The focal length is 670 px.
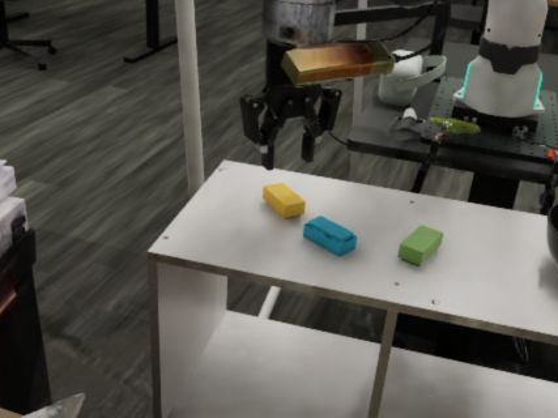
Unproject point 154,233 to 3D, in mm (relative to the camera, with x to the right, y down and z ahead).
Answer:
(-464, 90, 2498)

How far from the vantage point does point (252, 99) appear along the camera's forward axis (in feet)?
2.715

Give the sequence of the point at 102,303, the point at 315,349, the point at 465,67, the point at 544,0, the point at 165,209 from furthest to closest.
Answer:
the point at 165,209 → the point at 102,303 → the point at 465,67 → the point at 544,0 → the point at 315,349

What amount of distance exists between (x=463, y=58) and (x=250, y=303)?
997mm

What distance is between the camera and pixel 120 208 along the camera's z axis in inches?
104.25

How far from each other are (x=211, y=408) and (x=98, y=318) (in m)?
1.126

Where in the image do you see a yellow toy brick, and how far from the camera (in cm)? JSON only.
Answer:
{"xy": [285, 208], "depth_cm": 90.7}

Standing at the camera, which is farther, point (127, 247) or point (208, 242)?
point (127, 247)

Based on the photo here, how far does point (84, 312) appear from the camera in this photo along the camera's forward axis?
2057 millimetres

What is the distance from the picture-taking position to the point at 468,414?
1.033m

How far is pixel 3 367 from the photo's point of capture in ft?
4.727

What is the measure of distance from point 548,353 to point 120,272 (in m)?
1.391

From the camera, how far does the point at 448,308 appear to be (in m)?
0.764

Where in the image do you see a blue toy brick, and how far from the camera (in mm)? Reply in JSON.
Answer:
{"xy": [327, 235], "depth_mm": 851}

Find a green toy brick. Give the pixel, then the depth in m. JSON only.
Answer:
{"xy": [410, 246], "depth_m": 0.834}

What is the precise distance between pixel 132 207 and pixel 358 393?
1783mm

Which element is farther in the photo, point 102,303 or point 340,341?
point 102,303

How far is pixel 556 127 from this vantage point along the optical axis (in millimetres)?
1439

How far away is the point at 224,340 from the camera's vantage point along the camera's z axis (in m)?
1.146

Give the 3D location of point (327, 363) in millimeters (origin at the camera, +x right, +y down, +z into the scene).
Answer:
(80, 258, 1112)
